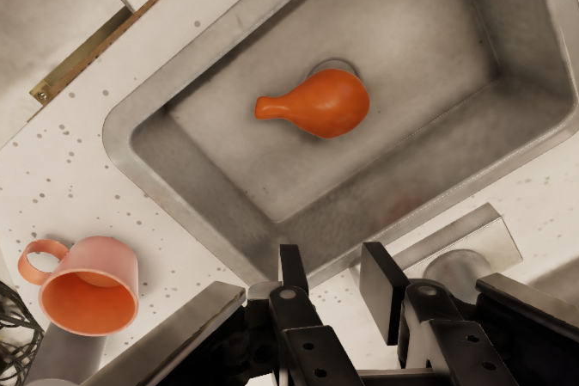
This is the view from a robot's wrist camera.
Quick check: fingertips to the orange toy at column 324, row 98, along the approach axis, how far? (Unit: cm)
14.7 centimeters
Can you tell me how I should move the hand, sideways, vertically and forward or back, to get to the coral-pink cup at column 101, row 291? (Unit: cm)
left 13.6 centimeters / down 8.0 centimeters / forward 12.3 centimeters
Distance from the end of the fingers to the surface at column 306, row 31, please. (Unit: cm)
18.5 centimeters
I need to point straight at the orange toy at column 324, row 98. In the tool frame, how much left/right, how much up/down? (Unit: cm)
right 1.9 centimeters / up 4.7 centimeters
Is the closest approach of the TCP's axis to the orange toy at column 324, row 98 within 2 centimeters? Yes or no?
no
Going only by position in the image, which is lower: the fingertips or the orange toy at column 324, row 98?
the fingertips
